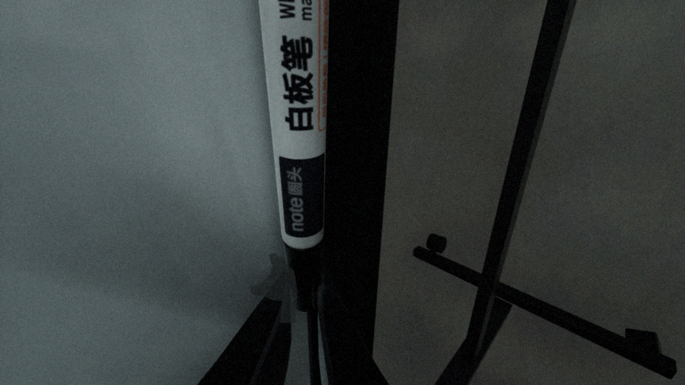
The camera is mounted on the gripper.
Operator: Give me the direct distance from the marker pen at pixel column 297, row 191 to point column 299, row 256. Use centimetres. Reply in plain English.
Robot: Best guess: 2.7 cm.
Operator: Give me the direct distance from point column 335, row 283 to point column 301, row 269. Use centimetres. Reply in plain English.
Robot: Best guess: 3.8 cm.
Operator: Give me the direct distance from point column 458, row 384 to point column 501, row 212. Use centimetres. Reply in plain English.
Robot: Best guess: 32.2 cm.
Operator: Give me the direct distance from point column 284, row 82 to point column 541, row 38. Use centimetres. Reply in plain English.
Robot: Best guess: 38.3 cm.
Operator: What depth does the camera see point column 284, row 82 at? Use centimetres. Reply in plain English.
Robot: Close to 6.3 cm.
